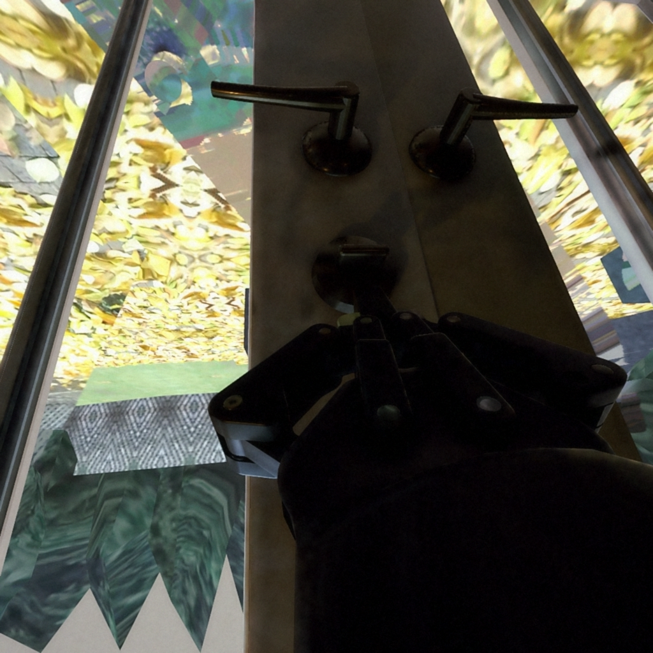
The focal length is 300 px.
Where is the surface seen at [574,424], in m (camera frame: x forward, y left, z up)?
(0.078, -0.064, -0.025)

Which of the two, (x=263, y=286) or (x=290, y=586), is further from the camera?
(x=263, y=286)

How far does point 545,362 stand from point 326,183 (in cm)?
23.4

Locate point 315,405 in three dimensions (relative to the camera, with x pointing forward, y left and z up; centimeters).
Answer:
(19.4, 0.7, -5.1)

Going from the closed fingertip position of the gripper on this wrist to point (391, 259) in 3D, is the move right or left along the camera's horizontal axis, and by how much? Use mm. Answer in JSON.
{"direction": "right", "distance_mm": 27}

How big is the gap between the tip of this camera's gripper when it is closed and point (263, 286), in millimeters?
88

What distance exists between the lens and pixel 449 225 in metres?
0.269

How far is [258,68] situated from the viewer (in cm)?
32.6

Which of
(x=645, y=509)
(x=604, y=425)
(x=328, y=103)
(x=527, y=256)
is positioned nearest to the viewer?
(x=645, y=509)

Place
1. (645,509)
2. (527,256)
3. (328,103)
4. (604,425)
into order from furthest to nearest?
(527,256) → (328,103) → (604,425) → (645,509)

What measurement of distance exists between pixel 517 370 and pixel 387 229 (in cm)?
17.2

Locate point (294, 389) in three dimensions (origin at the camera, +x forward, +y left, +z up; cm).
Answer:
(11.2, 1.2, -2.4)

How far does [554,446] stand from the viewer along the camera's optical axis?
7.2cm

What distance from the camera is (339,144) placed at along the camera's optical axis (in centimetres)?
26.9

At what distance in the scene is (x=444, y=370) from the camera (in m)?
0.090

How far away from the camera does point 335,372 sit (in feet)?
0.414

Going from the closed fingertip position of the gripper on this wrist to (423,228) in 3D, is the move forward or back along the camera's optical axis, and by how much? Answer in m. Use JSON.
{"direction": "forward", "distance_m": 0.092}

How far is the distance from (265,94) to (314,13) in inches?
10.50

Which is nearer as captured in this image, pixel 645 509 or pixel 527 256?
pixel 645 509

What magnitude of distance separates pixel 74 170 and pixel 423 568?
0.340 m

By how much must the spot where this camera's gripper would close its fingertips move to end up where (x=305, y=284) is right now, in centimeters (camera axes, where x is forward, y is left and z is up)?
(5.5, 3.9, 1.8)

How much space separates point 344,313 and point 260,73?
29.3 centimetres

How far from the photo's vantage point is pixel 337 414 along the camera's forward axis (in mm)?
86

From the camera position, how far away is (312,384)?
0.422 ft

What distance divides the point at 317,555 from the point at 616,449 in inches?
10.24

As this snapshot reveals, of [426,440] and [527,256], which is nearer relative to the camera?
[426,440]

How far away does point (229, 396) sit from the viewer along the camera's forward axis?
0.092 meters
